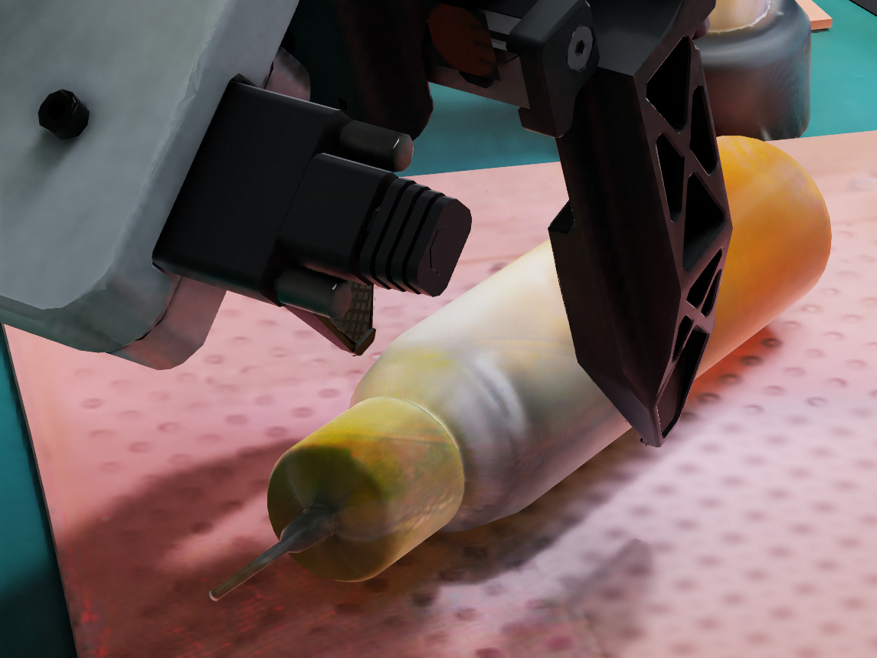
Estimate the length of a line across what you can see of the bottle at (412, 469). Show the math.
Real span ≈ 2.6 cm
Opposite edges: (357, 383), (453, 531)
Apparent span = sqrt((453 - 357)^2 + (531 - 383)^2) = 176 px
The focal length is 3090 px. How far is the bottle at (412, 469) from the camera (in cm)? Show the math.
Distance from the camera = focal length * real span / apparent span = 3090 * 2.6 / 176 = 45.6 cm
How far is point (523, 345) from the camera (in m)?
0.448
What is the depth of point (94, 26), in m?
0.353
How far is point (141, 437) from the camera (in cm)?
48.3
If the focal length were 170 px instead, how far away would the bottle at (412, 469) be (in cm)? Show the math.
Distance from the camera = focal length * real span / apparent span = 170 * 2.6 / 176 = 2.5 cm
